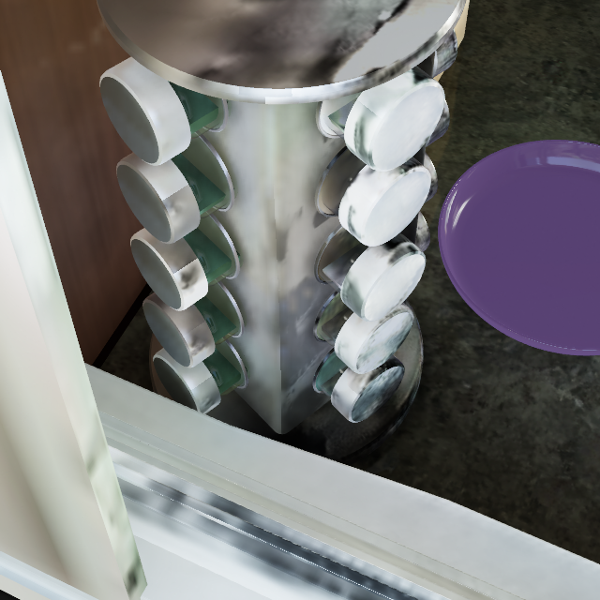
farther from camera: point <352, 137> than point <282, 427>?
No.

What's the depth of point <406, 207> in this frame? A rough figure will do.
From where the picture was taken, point <406, 207> is about 56 centimetres away.

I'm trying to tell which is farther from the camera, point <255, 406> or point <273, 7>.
Of point <255, 406> and point <273, 7>, the one with the larger depth is point <255, 406>.

